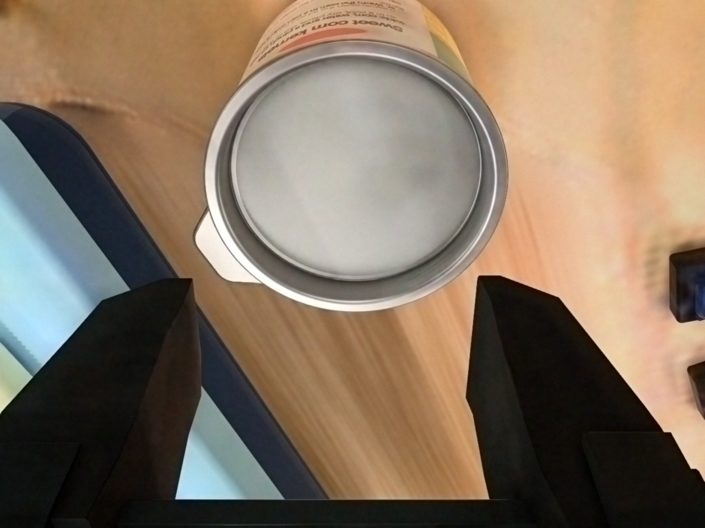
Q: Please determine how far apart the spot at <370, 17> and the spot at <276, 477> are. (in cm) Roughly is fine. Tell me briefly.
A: About 15 cm.
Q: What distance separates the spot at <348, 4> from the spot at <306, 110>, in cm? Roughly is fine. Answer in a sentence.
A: That's roughly 3 cm.
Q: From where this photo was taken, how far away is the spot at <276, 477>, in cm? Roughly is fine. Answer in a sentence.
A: I'd say 22 cm.
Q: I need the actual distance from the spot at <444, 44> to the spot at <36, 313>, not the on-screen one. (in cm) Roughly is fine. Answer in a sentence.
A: My estimate is 10 cm.
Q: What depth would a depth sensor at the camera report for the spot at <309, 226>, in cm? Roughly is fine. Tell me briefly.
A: Looks like 15 cm.
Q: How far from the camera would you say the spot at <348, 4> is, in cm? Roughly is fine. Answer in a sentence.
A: The camera is 15 cm from the spot at <348, 4>.
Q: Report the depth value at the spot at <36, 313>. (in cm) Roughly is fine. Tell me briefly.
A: About 12 cm.
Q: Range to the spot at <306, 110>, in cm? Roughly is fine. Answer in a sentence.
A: It's about 13 cm away.
